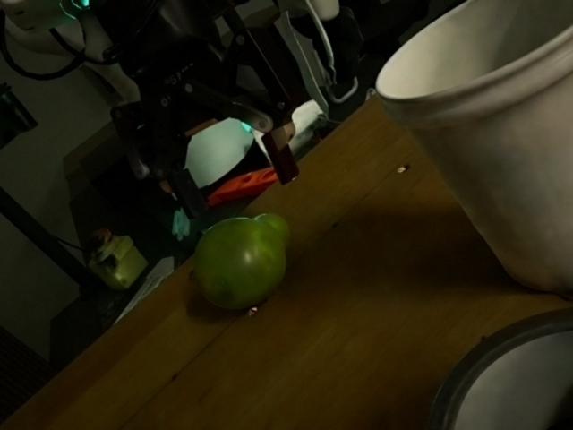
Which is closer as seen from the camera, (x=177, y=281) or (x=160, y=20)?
(x=160, y=20)

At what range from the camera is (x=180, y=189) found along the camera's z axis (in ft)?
1.234

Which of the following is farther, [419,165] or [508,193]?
[419,165]

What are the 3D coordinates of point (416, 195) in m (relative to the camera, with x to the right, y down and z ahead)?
(0.092, -0.014, 0.338)

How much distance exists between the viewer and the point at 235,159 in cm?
76.5

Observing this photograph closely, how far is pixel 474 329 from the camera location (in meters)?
0.229

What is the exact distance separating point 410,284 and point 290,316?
0.272ft

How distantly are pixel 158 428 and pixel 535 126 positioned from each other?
27.1cm

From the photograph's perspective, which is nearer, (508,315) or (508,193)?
(508,193)

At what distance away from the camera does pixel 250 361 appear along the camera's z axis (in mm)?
302

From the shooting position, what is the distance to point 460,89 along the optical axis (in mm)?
157

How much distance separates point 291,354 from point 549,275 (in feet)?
0.480

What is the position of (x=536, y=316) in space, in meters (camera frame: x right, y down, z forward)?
(0.083, 0.034, 0.159)

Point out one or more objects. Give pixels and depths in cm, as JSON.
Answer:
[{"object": "emergency stop button", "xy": [120, 260], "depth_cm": 73.5}, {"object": "green avocado", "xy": [232, 247], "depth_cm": 31.2}]

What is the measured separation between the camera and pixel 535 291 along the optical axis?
8.88 inches

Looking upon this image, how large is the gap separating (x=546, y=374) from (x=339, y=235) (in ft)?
0.662

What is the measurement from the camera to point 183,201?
37.8cm

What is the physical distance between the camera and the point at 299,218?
0.408 meters
